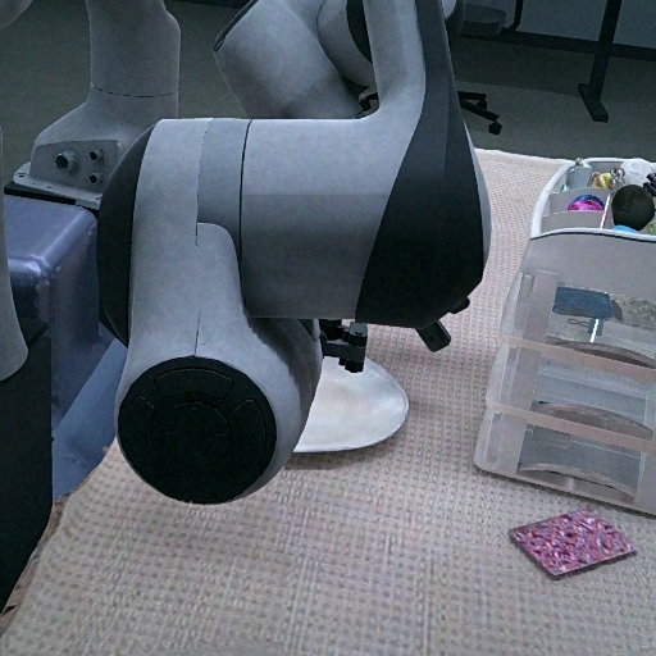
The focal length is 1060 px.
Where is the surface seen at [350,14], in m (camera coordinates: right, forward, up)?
(0.018, 0.870, 0.257)

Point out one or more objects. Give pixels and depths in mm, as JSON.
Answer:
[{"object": "purple patterned flat packet", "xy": [566, 541], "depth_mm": 815}]

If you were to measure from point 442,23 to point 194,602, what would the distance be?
417 mm

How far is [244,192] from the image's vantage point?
1.539 feet

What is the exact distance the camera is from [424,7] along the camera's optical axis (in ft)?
1.632

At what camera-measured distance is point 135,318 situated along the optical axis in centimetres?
47.5

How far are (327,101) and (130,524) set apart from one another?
1.278 feet

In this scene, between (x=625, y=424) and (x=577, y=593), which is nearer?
(x=577, y=593)

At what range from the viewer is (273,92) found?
898 mm

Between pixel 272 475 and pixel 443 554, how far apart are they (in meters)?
0.349

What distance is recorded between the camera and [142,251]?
0.474 metres

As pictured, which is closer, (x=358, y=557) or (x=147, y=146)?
(x=147, y=146)

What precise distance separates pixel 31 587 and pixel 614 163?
0.615m

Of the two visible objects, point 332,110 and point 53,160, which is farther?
point 53,160

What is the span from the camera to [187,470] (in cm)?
46.1

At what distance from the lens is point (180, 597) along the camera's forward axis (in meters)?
0.717

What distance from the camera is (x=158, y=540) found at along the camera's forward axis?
769 mm

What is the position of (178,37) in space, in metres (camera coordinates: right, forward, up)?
(-0.186, 1.322, 0.362)
